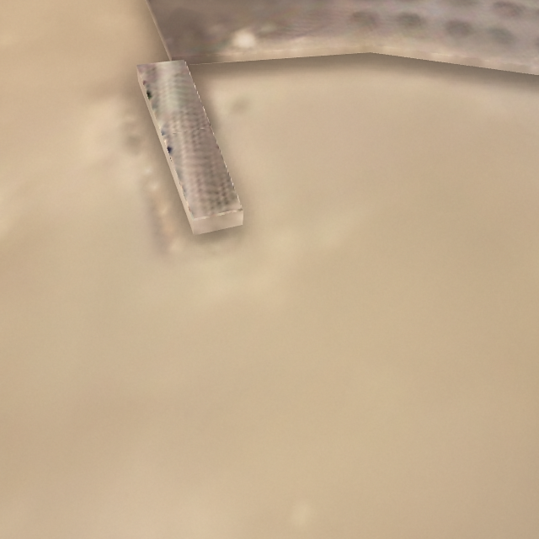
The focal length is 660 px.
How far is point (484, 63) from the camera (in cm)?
25.1
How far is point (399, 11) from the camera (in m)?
0.263
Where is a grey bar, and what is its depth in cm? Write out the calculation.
Position in the image: (167, 79)
Opposite edges: (165, 153), (214, 135)
Apparent size = √((214 − 165)² + (153 − 135)²) = 52 px
Actual size ≈ 1.7 cm
Depth = focal length × actual size ÷ apparent size = 660 × 1.7 ÷ 52 = 21.6 cm
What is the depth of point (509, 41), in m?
0.257
